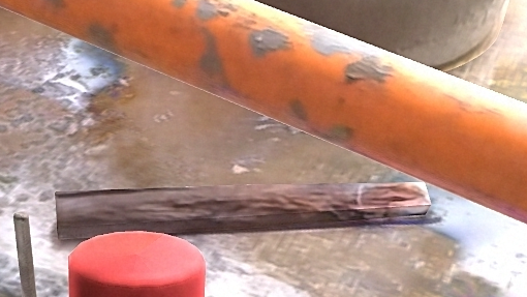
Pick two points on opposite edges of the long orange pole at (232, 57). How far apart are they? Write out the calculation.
True size ≈ 8.1 cm
Edge pixels: (217, 96), (256, 1)
Size in the image = √((256 − 217)² + (96 − 1)²) = 103 px
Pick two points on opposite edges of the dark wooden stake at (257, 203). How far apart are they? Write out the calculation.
True size ≈ 43.9 cm
Edge pixels: (55, 215), (427, 193)
Size in the image = √((427 − 55)² + (215 − 193)²) = 373 px
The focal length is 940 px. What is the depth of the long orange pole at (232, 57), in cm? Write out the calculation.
Distance from the camera = focal length × true size ÷ size in the image = 940 × 8.1 ÷ 103 = 73.9 cm
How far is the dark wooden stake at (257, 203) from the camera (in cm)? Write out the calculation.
Distance from the camera = focal length × true size ÷ size in the image = 940 × 43.9 ÷ 373 = 110.6 cm
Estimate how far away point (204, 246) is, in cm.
107.1
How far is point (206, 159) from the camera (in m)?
1.202
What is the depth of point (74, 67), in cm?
137.0
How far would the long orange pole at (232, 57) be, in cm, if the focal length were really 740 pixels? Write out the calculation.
Distance from the camera = focal length × true size ÷ size in the image = 740 × 8.1 ÷ 103 = 58.2 cm
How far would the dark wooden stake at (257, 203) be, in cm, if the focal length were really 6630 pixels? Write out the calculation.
Distance from the camera = focal length × true size ÷ size in the image = 6630 × 43.9 ÷ 373 = 780.3 cm
